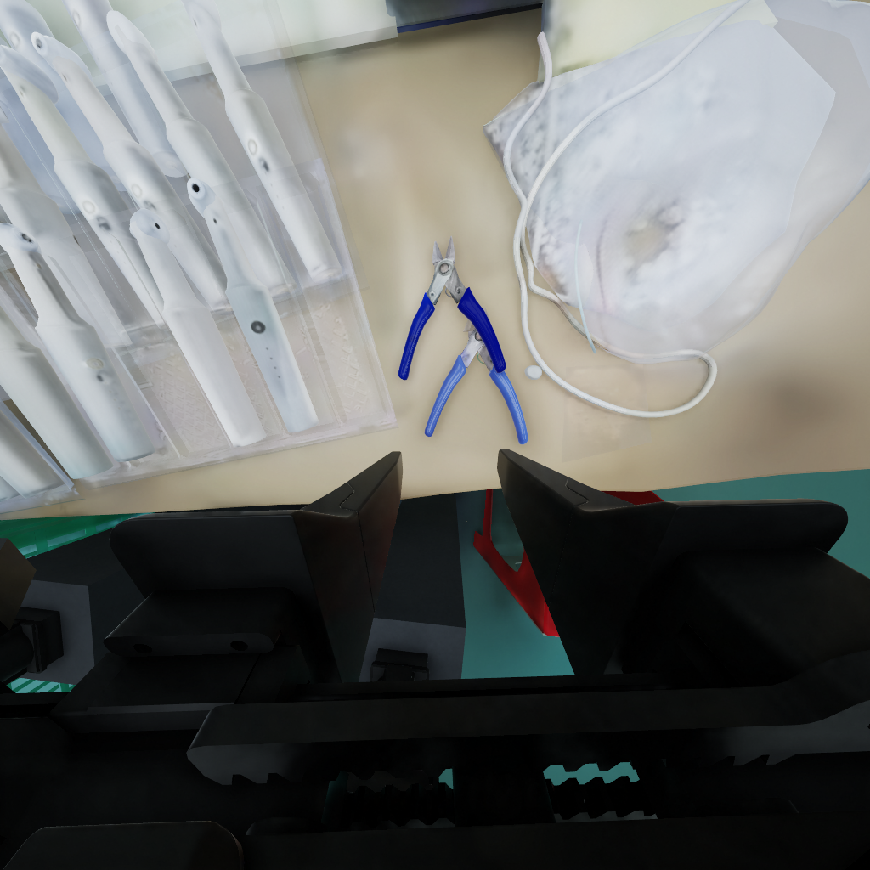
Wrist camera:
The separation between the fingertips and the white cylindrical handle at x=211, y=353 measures 0.244 m.
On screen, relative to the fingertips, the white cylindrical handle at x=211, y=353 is higher.
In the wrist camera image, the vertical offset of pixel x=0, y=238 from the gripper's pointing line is 0.114 m up.
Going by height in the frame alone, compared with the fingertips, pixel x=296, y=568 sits lower.
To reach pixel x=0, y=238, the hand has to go left.
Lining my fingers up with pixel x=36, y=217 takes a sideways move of 0.341 m left.
